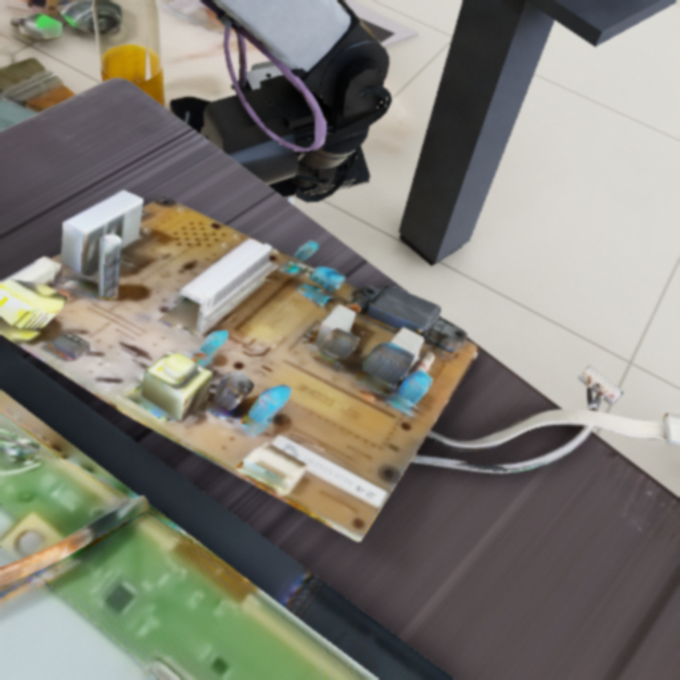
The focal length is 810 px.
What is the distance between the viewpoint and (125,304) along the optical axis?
0.302 m

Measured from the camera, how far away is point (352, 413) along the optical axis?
287mm

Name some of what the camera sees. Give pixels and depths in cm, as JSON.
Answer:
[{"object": "power supply board", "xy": [284, 353], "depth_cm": 30.3}]

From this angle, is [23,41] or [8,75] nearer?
[8,75]

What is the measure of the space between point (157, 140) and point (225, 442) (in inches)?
7.55

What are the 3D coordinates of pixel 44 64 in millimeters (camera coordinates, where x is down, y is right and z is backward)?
(-334, -358, -982)

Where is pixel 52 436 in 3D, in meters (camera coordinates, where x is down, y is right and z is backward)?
(0.033, -0.098, -0.276)

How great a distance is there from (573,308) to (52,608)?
70.7 centimetres

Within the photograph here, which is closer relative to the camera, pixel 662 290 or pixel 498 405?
pixel 498 405

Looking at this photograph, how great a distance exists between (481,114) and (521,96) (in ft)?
0.158

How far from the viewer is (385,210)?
0.909m

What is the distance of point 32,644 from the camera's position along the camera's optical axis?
23.8 cm

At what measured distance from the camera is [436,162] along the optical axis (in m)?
0.775

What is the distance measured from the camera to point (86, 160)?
37.8 cm

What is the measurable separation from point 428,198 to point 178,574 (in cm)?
61.2

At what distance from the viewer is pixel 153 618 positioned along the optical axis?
0.246m

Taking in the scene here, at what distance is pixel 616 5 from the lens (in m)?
0.572
